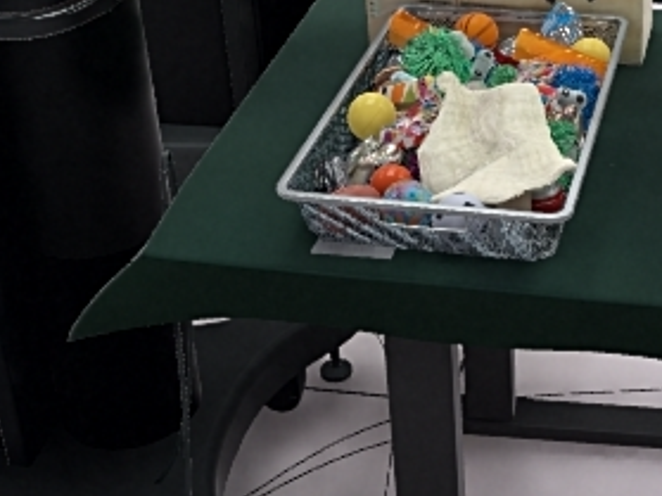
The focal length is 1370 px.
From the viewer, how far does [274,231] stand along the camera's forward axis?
1.565 meters

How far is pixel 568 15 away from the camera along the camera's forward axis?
5.885ft

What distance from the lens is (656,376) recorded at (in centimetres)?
243.5

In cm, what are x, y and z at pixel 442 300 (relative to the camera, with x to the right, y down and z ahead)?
(11.8, 5.5, 145.6)

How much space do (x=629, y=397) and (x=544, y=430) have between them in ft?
0.660

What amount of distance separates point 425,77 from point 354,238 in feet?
0.760

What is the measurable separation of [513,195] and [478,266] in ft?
0.289

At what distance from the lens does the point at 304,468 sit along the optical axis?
2328 mm

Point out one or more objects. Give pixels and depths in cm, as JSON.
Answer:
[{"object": "grey mesh bin", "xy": [376, 248], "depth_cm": 151.8}, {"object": "cream cloth", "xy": [475, 145], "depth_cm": 156.3}]

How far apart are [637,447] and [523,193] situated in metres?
0.925

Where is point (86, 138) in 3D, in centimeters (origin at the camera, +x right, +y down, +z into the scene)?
(-32.0, -14.5, 184.0)

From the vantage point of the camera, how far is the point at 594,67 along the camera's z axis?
1740mm

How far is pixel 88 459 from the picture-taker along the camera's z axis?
2.110 metres

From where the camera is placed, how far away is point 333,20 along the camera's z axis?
2052 mm

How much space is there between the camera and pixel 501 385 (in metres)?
2.275
